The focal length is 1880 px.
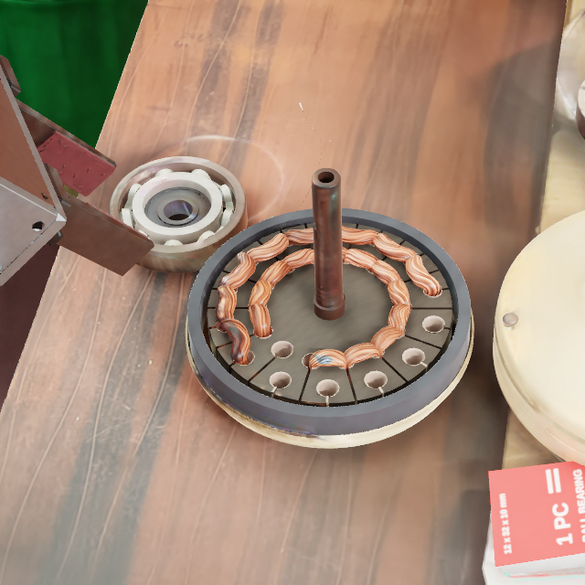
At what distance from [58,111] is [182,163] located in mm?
1094

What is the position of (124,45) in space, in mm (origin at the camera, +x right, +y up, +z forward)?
(-191, 282, 2148)

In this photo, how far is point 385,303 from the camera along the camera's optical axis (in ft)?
3.326

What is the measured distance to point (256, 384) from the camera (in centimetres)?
97.8

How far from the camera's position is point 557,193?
111.4cm

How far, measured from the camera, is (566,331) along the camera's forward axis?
38.11 inches

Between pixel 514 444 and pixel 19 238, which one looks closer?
pixel 19 238

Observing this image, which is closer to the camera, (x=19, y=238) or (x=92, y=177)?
(x=19, y=238)

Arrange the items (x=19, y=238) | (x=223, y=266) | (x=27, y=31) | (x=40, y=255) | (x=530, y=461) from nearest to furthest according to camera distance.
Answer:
1. (x=19, y=238)
2. (x=530, y=461)
3. (x=223, y=266)
4. (x=40, y=255)
5. (x=27, y=31)

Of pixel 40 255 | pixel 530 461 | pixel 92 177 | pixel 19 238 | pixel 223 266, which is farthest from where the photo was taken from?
pixel 40 255

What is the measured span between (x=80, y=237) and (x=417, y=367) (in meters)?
0.213

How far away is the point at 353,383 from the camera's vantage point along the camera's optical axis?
3.204 feet

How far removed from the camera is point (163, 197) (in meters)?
1.116

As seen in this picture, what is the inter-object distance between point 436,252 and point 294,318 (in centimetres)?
9.0

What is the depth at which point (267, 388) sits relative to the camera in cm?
97.6

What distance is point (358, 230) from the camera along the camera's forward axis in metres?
1.044

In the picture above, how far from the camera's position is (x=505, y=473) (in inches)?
37.75

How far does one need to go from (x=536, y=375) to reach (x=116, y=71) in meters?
1.288

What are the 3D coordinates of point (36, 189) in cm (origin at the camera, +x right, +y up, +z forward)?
(-10.7, 4.3, 78.8)

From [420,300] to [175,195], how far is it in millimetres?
183

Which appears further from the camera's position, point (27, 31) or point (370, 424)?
point (27, 31)

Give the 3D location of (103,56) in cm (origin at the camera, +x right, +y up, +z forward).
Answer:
(-21.5, 26.9, 214.1)

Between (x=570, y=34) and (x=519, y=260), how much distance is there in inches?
9.98
